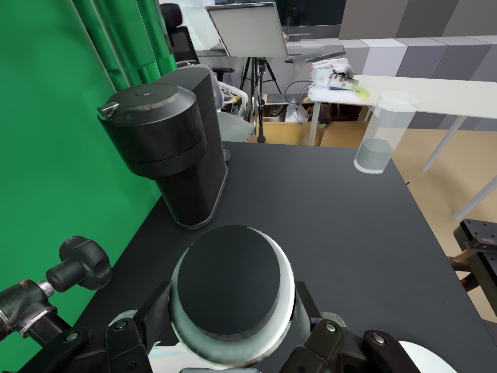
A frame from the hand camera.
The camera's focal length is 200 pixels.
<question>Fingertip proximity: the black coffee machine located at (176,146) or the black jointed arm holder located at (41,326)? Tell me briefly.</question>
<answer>Pretty sure it's the black jointed arm holder.</answer>
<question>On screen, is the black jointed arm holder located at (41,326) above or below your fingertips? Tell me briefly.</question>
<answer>The black jointed arm holder located at (41,326) appears below the fingertips in the picture.</answer>
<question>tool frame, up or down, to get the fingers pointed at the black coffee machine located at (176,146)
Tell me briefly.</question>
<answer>Go up.</answer>
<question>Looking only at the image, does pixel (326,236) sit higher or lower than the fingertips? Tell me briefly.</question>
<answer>Pixel (326,236) is higher in the image.</answer>
